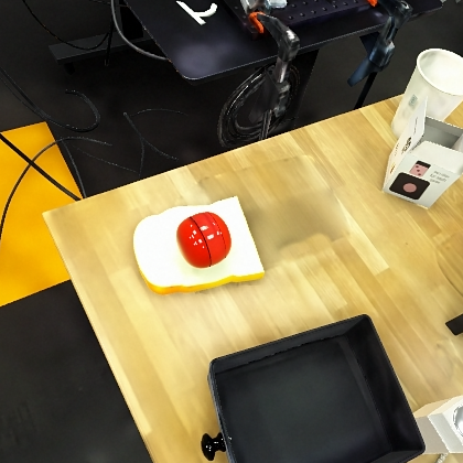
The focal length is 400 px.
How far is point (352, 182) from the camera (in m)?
0.56
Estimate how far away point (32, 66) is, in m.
1.48
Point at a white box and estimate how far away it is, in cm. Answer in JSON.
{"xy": [434, 149], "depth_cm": 48.6}
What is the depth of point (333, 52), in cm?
185.4
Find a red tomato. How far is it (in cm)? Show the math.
Position in the image: (213, 237)
Edge pixels: (200, 212), (220, 261)
Span in pixels = √((220 − 200)² + (261 − 212)²) = 53 px
Actual span ≈ 5.4 cm
Depth = focal length × actual span / span in pixels = 400 × 5.4 / 53 = 40.8 cm
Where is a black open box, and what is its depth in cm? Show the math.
Position in the image: (273, 429)
Edge pixels: (206, 458), (395, 374)
Span in pixels = √((395 − 206)² + (458 − 374)²) = 207 px
Actual span ≈ 19.0 cm
Depth = focal length × actual span / span in pixels = 400 × 19.0 / 207 = 36.7 cm
